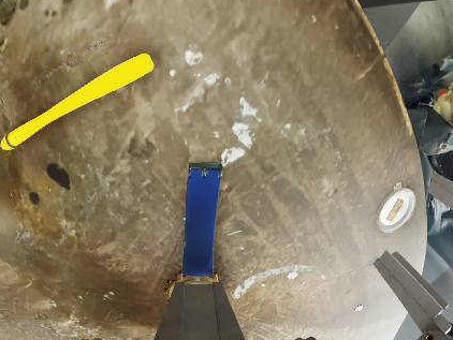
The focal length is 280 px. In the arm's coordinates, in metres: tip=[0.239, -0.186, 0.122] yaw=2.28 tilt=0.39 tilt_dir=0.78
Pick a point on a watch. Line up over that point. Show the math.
Watch: pixel (194, 226)
Spot straight below the gripper: (196, 253)
Offset right in the image ≈ -0.001 m
Offset up in the image ≈ 0.021 m
Image right, in the arm's axes = (cos(yaw), sin(yaw)) = (cos(2.28), sin(2.28)) = (-0.651, 0.759)
Image up, in the arm's axes = (-sin(yaw), cos(yaw)) = (-0.759, -0.651)
Move = offset right × image right + offset up × image up = -0.001 × (-0.651, 0.759) + 0.021 × (-0.759, -0.651) = (-0.015, -0.014) m
Target = tip + move = (0.239, -0.186) + (-0.015, -0.014) = (0.224, -0.200) m
Length of the move = √((-0.015)² + (-0.014)²) = 0.021 m
Lined up already (within 0.02 m)? 0.021 ≥ 0.02, so no
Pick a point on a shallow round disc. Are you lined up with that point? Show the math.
Shallow round disc: pixel (392, 208)
Spot straight below the gripper: (196, 253)
Offset right in the image ≈ 0.137 m
Offset up in the image ≈ 0.022 m
Image right, in the arm's axes = (cos(yaw), sin(yaw)) = (cos(2.28), sin(2.28)) = (-0.651, 0.759)
Image up, in the arm's axes = (-sin(yaw), cos(yaw)) = (-0.759, -0.651)
Move = offset right × image right + offset up × image up = 0.137 × (-0.651, 0.759) + 0.022 × (-0.759, -0.651) = (-0.106, 0.090) m
Target = tip + move = (0.239, -0.186) + (-0.106, 0.090) = (0.133, -0.096) m
Length of the move = √((-0.106)² + 0.090²) = 0.139 m
Lined up (within 0.02 m)? 0.139 ≥ 0.02, so no
